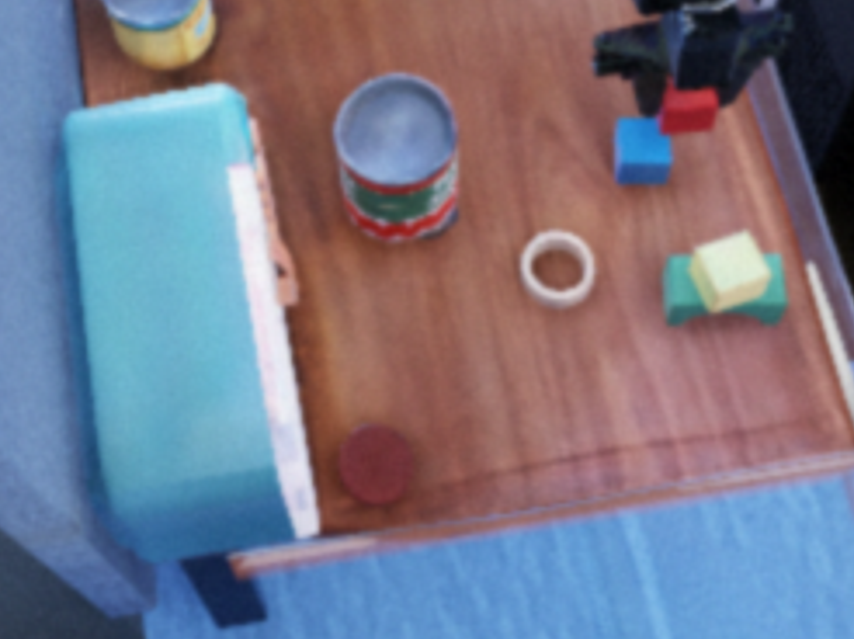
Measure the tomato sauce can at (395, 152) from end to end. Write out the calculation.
True span ≈ 9.9 cm
Opposite edges: (395, 73), (395, 239)
Span in the image = 239 - 73 = 166 px
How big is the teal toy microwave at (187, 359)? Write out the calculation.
True span ≈ 23.6 cm
Opposite edges: (159, 94), (208, 554)
Span in the image = sqrt((208 - 159)^2 + (554 - 94)^2) = 463 px
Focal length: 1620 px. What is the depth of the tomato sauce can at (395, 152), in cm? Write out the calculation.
Depth = focal length * true span / span in the image = 1620 * 9.9 / 166 = 96.6 cm
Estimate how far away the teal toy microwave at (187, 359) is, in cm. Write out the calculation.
Depth = focal length * true span / span in the image = 1620 * 23.6 / 463 = 82.6 cm
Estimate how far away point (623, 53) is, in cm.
84.7
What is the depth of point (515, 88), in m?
0.99
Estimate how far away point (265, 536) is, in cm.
83.0
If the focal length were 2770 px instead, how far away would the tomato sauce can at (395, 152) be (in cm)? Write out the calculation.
Depth = focal length * true span / span in the image = 2770 * 9.9 / 166 = 165.2 cm
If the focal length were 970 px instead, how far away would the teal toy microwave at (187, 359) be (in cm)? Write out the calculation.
Depth = focal length * true span / span in the image = 970 * 23.6 / 463 = 49.4 cm
